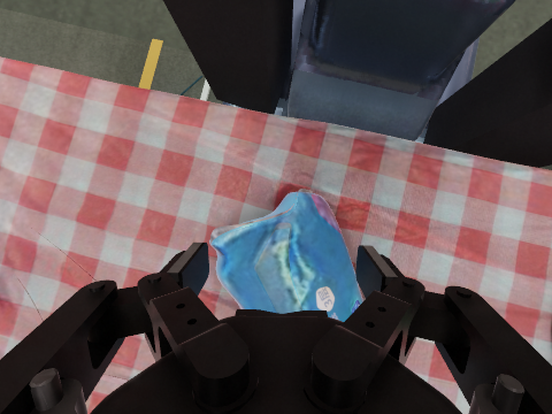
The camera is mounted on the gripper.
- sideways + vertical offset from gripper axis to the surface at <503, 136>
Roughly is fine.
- The in-plane displacement from the gripper axis to the surface at <503, 136> amounts to 34 centimetres to the right and 7 centimetres up.
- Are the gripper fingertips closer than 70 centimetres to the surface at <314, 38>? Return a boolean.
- true
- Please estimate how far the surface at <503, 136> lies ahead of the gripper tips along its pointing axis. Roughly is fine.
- To be level with the surface at <503, 136>, the gripper must still advance 27 centimetres.
